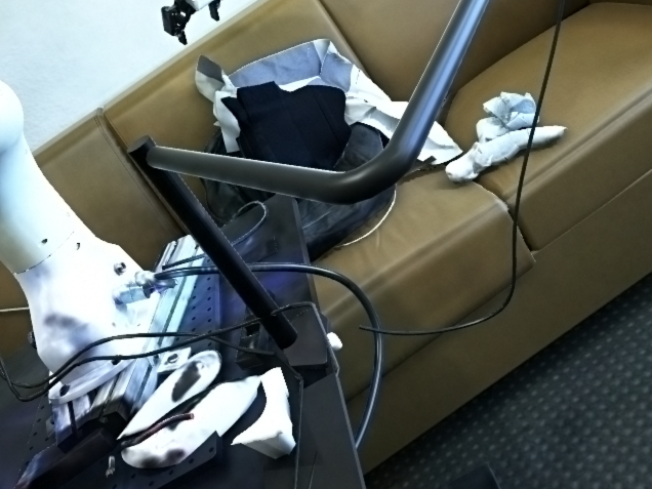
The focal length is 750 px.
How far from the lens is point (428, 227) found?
144.6cm

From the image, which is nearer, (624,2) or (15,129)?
(15,129)

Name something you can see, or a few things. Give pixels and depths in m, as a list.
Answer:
- white sock (511, 145): 1.448 m

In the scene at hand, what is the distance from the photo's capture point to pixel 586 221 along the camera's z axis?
1489 millimetres

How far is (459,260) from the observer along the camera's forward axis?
4.713 ft

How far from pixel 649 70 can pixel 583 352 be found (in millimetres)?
600

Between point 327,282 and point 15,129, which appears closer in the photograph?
point 15,129

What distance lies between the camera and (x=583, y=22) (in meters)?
1.72

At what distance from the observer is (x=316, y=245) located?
58.04 inches

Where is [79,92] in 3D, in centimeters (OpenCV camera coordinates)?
(-61.9, -38.0, 183.3)

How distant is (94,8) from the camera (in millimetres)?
1756

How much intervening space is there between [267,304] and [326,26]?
42.69 inches

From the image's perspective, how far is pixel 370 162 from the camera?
473 mm

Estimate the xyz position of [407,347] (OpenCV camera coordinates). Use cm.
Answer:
(15.3, 19.0, 147.7)

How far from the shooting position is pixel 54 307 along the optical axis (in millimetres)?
952

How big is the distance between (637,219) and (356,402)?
65.9cm

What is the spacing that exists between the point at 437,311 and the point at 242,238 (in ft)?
1.76
